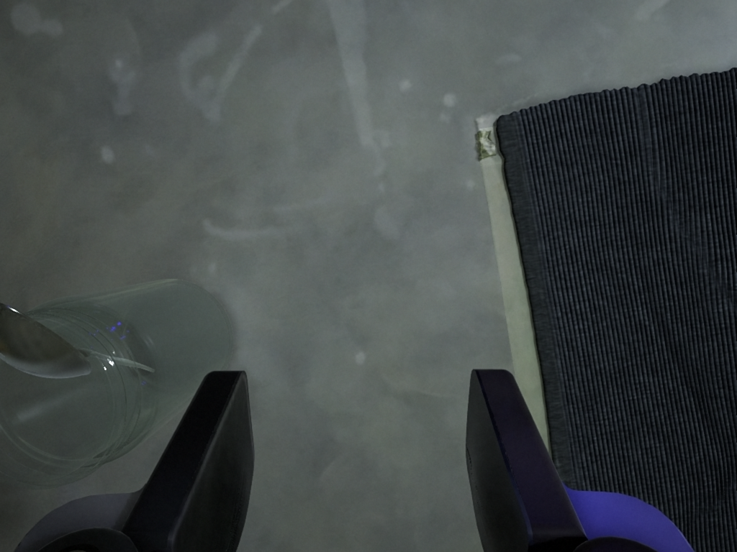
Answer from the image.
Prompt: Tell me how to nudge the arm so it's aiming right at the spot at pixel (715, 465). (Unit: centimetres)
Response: Right 21.5 cm, down 16.0 cm

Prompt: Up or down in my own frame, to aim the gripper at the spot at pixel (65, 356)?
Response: Down

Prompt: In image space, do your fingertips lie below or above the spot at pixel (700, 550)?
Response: Above

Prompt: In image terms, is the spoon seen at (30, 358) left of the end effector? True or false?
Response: True

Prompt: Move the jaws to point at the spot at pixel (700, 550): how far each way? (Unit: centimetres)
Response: Right 20.9 cm, down 21.3 cm

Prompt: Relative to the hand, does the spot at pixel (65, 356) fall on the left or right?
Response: Left

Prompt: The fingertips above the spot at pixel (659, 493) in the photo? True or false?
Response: True

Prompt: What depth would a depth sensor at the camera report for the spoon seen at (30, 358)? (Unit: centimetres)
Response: 17.1 cm

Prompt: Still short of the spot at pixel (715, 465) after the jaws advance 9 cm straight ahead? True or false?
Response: True

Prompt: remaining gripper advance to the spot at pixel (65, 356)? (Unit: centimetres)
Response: 7.5 cm

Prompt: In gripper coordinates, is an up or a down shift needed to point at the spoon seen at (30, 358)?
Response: Down

